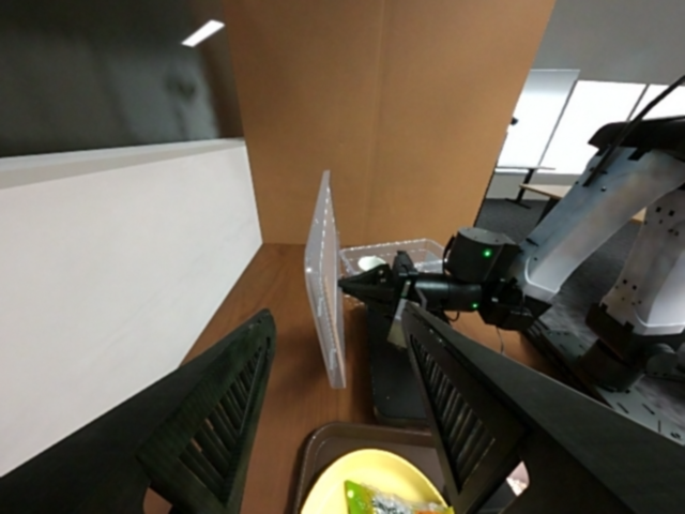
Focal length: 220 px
### How should I move, left or right, to get my gripper in line with the surface at column 58, row 389? Answer in JSON.
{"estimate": "left"}

### How distant is the yellow plate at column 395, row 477 from the gripper fingertips (centimetres)? Answer in JSON.
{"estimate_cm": 34}

### how much sideways and how much vertical for the gripper to target the surface at column 666, row 146
In centimetres, please. Answer in JSON. Count right and up as positive.
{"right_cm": 29, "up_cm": 6}

### If I wanted my jaws lined up with the clear plastic lid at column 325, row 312, how far would I slide sideways (centimetres)? Answer in JSON. Use signs: + is right.
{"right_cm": -1}

### wrist camera vertical offset from the gripper's centerline to the surface at column 379, row 508
In centimetres, please. Answer in JSON. Use signs: + is up.
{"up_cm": -32}

